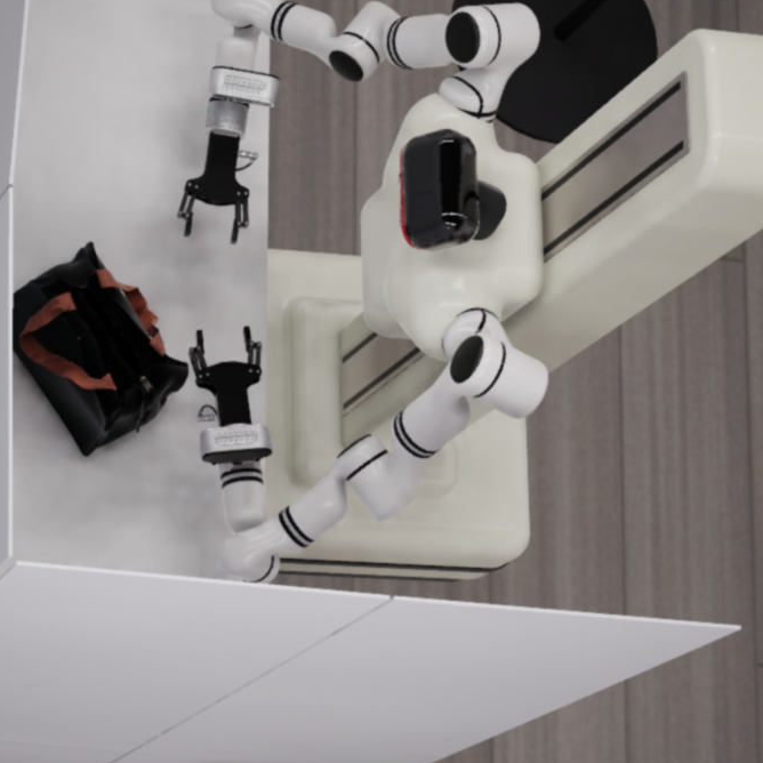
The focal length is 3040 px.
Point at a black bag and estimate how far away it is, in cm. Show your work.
Location: (74, 331)
Edges: (38, 386), (150, 311)
Span in the image = √((150 - 38)² + (386 - 311)²) = 135 px
True span ≈ 19.2 cm
Depth = focal length × true span / span in the image = 3040 × 19.2 / 135 = 432.4 cm
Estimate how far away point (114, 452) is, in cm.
429.2
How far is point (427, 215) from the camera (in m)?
3.878
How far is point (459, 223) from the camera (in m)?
3.868
